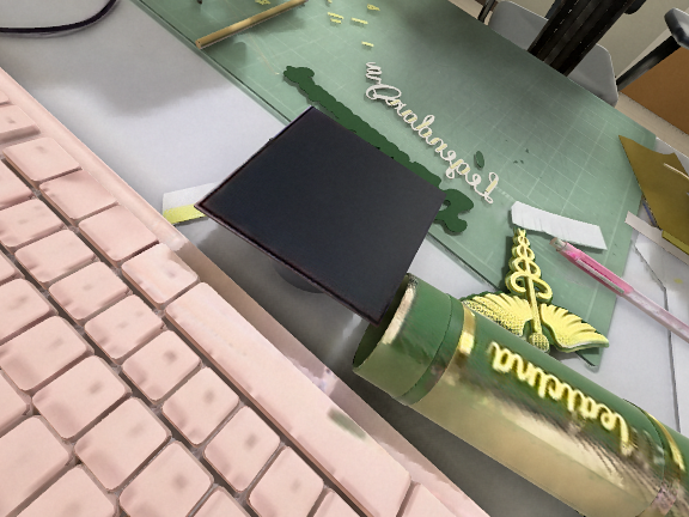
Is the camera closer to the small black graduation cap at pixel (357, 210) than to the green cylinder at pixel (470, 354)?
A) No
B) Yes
A) No
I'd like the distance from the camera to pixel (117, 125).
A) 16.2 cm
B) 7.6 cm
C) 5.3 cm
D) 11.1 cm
A) 16.2 cm
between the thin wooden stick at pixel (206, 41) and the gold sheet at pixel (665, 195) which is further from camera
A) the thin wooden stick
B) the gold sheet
B) the gold sheet
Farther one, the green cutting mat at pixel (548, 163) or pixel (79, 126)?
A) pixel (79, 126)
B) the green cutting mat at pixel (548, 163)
B) the green cutting mat at pixel (548, 163)
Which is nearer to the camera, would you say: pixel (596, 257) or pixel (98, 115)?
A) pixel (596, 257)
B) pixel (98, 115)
B) pixel (98, 115)
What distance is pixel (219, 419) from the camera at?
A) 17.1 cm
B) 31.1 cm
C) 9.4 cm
C) 9.4 cm
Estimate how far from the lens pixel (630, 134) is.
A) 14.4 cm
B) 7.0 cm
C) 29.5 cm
C) 29.5 cm
